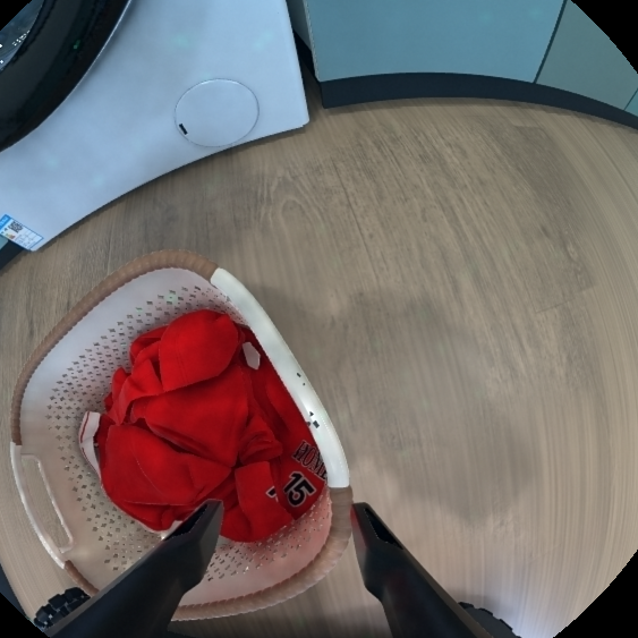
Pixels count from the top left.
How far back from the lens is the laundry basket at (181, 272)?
The camera is 170 mm from the laundry basket at (181, 272).

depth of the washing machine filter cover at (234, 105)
The washing machine filter cover at (234, 105) sits about 272 mm away.

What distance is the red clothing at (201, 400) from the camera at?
Looks like 206 mm.

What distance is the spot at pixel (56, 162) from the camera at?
About 228 mm from the camera.

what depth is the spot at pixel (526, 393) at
Maybe 245 mm.

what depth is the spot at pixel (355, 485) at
243 mm or so.

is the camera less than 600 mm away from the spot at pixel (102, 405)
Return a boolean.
True

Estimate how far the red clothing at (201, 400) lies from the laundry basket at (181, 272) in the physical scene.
Just about 102 mm.

